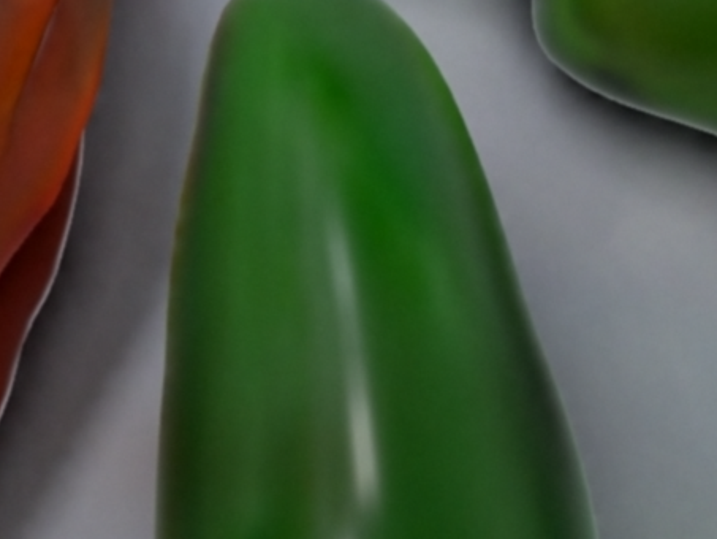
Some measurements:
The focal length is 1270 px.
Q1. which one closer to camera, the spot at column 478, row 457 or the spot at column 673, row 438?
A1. The spot at column 478, row 457

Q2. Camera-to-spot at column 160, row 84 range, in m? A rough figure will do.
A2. About 0.18 meters

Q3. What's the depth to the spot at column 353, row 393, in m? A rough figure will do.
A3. About 0.09 meters

